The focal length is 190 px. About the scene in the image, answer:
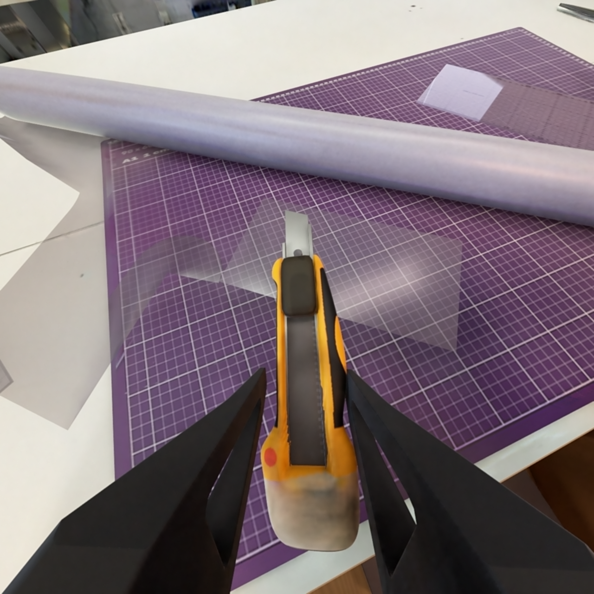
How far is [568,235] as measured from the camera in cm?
23.4

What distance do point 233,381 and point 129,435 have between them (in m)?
0.104

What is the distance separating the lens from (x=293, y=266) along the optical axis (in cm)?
11.4

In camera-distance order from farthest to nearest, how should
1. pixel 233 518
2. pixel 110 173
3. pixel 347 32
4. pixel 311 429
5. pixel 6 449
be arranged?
pixel 347 32 > pixel 110 173 > pixel 6 449 > pixel 311 429 > pixel 233 518

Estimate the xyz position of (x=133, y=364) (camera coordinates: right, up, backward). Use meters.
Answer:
(-0.172, -0.072, -0.200)

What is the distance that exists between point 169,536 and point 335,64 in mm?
653

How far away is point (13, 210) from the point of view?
11.33 inches

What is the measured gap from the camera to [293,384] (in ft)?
0.334

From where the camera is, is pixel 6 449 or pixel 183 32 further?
pixel 183 32

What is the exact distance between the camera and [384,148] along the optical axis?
21.7cm

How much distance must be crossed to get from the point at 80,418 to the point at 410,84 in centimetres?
69.7

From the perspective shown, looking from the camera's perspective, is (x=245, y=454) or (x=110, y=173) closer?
(x=245, y=454)

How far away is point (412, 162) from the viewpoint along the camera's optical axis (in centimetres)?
21.7

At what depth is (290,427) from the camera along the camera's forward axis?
0.096 m

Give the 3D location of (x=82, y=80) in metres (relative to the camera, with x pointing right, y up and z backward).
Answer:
(-0.309, 0.313, -0.274)

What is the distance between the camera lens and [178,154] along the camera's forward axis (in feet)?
1.026

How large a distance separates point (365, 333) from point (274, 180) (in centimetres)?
25.3
